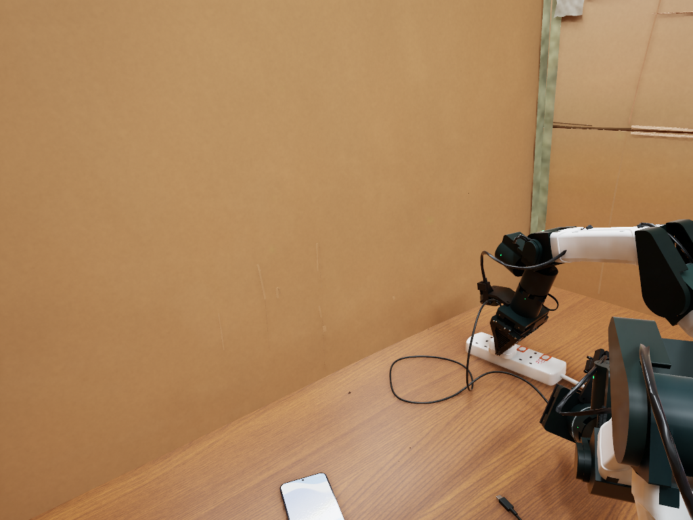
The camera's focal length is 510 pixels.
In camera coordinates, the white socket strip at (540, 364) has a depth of 103cm.
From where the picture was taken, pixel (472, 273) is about 132cm away.
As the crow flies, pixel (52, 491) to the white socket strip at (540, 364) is 89cm.
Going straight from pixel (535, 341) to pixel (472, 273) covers 24cm.
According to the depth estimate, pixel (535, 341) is 117cm from the camera.
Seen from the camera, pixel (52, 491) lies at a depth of 78cm.
